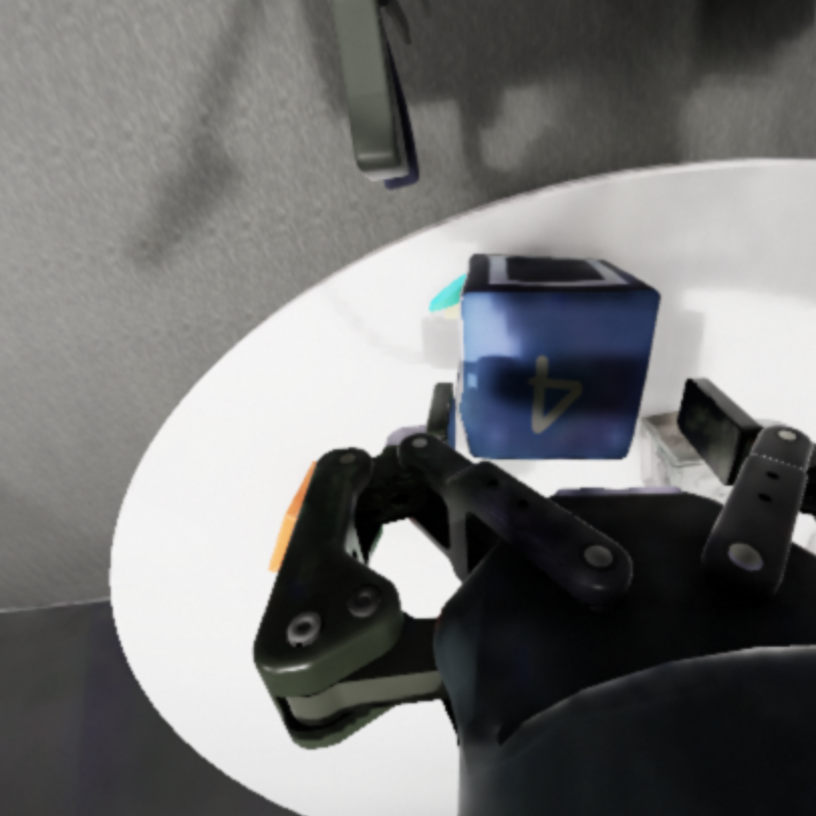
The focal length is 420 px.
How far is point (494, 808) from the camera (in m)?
0.044
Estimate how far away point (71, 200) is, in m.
0.887
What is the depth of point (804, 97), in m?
0.789
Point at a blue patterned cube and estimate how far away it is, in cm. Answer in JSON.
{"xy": [571, 385], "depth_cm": 17.5}
